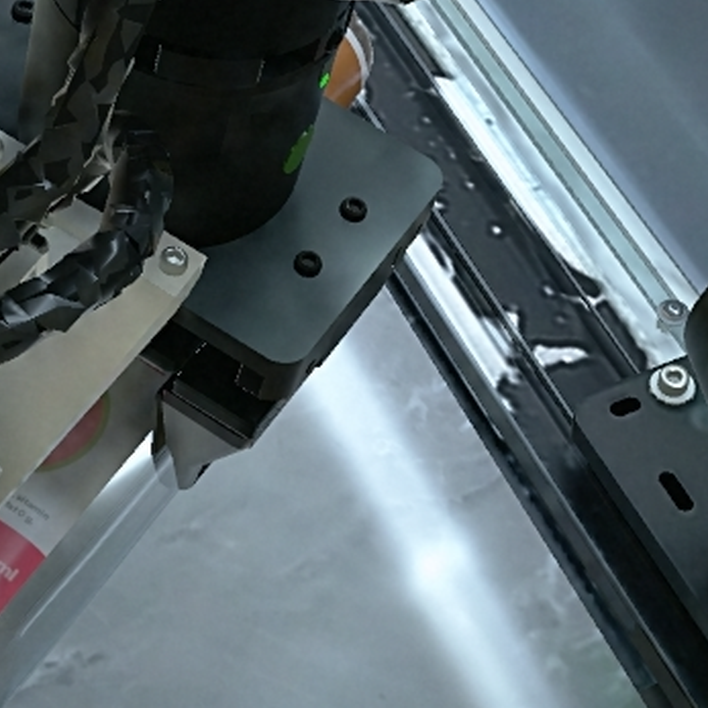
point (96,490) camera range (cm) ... 44.6
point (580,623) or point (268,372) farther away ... point (580,623)
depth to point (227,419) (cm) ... 42.1
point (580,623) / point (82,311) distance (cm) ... 37.2
